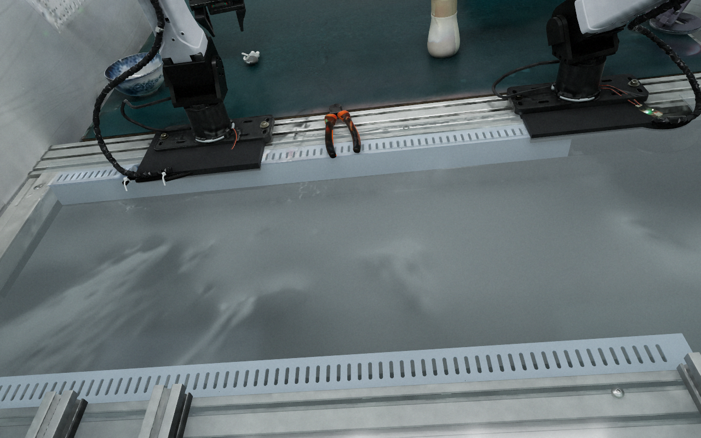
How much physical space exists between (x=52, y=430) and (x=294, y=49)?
2.735 feet

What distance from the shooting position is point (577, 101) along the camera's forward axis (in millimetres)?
723

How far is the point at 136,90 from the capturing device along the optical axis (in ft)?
3.028

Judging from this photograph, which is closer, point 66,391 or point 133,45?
point 66,391

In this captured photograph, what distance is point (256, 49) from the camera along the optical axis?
3.463 feet

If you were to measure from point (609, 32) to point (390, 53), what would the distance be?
41.8 cm

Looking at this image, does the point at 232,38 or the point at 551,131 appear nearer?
the point at 551,131

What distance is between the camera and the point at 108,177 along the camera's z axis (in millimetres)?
772

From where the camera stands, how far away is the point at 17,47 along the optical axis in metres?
0.816

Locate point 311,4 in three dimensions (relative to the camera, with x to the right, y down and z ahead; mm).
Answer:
(-99, -549, 1204)

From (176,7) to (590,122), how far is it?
0.615 meters

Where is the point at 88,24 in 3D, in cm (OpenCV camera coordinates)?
(-57.1, -42.5, 102.6)

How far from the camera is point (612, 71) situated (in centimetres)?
80.5

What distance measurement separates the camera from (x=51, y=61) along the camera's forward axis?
0.899 meters

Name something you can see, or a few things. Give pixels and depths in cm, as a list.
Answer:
- cream coloured container [444,24]: 87.0 cm

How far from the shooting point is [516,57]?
88.1 centimetres

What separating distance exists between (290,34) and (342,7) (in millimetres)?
167
